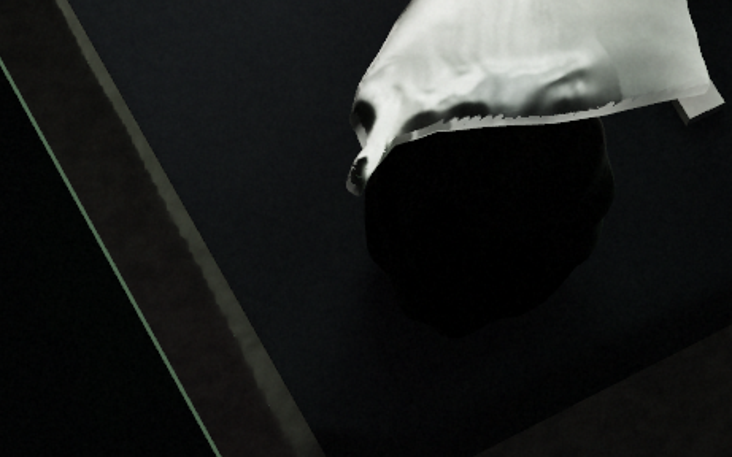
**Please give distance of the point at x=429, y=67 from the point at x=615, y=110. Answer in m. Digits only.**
0.24

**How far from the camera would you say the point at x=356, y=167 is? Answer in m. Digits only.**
3.40

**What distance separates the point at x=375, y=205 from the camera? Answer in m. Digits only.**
3.77

